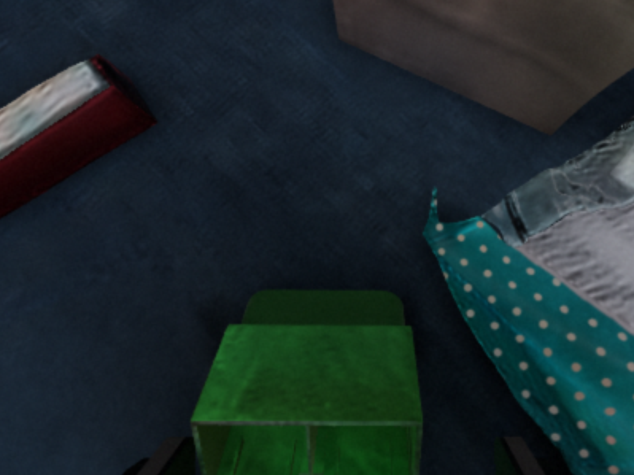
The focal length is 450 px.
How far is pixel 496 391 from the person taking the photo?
185 mm

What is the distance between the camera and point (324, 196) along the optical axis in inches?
7.96

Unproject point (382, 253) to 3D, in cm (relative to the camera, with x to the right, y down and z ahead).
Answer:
(2.9, 0.5, 19.6)

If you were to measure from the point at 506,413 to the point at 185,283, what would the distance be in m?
0.139

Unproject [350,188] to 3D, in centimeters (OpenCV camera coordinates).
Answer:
(1.6, -2.4, 20.1)

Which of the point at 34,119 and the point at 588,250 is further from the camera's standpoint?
the point at 34,119

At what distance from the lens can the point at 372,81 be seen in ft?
0.676

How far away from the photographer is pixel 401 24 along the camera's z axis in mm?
175

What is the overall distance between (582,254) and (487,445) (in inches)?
3.19

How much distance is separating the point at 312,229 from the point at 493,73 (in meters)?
0.102

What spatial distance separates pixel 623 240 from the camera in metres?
0.158

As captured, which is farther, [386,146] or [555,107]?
[386,146]

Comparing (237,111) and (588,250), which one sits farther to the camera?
(237,111)

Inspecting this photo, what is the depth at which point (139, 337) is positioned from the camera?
8.03 inches

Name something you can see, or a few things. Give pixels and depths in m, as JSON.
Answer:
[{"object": "green holder", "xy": [270, 447], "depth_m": 0.164}]

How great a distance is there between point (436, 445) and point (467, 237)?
0.261 ft

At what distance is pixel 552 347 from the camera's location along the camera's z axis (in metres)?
0.159

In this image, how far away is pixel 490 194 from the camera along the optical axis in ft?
0.636
